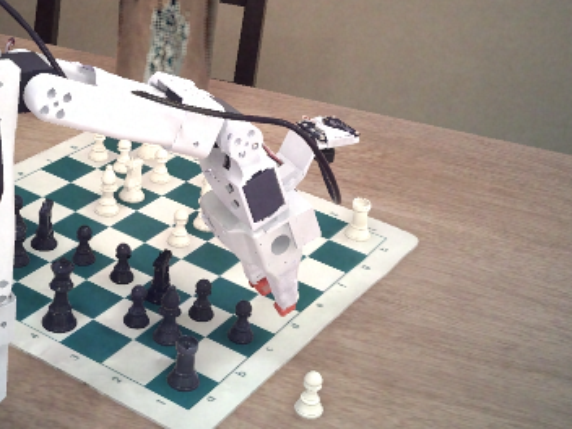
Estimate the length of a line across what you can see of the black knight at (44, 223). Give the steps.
Physical size ≈ 4.3 cm
Edge pixels: (44, 200), (44, 251)
Apparent size = 251 - 200 = 51 px
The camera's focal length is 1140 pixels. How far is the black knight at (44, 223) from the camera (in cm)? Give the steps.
Depth = focal length * physical size / apparent size = 1140 * 4.3 / 51 = 96.1 cm
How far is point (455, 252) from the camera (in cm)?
100.5
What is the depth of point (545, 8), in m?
2.580
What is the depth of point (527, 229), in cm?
105.6
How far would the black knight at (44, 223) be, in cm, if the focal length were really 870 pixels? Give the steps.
Depth = focal length * physical size / apparent size = 870 * 4.3 / 51 = 73.4 cm
